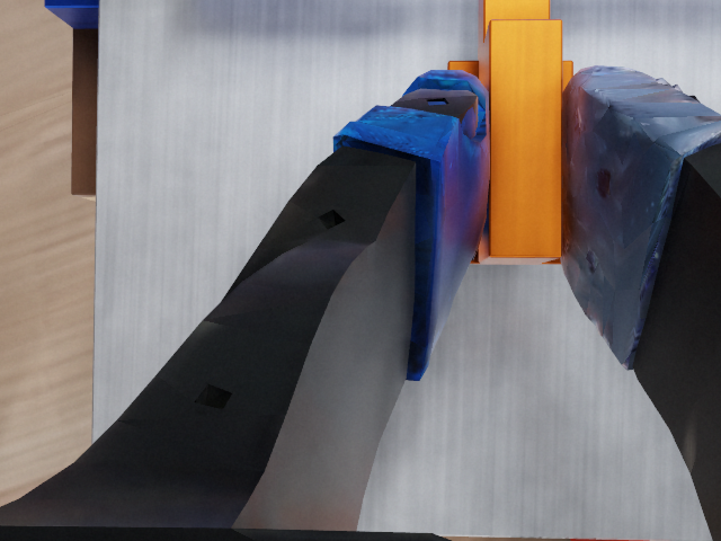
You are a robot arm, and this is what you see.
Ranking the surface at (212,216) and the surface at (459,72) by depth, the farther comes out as the surface at (212,216).
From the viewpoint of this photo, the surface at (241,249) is 0.150 m away.
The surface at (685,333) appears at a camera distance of 0.095 m.
